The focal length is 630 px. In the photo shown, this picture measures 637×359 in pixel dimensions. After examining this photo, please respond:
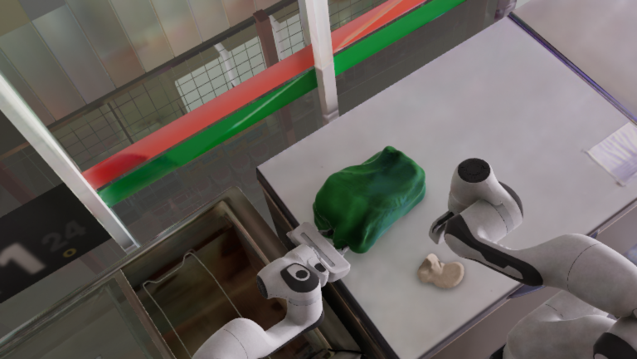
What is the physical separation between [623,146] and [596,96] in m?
0.207

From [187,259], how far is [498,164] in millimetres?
1104

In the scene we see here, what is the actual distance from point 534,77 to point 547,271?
3.882 ft

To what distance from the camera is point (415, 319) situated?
1.808 meters

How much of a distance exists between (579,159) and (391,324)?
0.818 meters

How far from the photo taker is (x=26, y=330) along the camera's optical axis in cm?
196.3

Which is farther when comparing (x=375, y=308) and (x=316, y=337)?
(x=316, y=337)

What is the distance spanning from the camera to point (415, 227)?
1946 millimetres

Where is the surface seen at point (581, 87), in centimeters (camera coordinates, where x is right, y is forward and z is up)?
(90.3, 216.1, 31.4)

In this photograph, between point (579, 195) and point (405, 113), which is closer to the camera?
point (579, 195)

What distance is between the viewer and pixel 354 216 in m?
1.836

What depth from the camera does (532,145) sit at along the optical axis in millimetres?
2061

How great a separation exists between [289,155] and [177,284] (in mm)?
642

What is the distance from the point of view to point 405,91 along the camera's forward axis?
2215 mm

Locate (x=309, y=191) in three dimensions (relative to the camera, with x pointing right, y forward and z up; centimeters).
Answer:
(-2.8, 204.9, -3.9)

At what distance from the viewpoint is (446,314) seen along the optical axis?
180.8 cm

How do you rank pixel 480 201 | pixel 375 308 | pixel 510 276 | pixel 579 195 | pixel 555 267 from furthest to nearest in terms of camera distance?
1. pixel 579 195
2. pixel 375 308
3. pixel 480 201
4. pixel 510 276
5. pixel 555 267

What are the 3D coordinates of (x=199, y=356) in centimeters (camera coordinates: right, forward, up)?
(-27.7, 146.7, -41.2)

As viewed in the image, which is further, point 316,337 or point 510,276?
point 316,337

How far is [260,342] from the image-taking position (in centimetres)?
153.9

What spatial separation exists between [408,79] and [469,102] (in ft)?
0.768

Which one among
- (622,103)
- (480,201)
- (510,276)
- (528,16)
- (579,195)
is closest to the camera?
(510,276)

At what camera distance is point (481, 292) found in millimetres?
1831
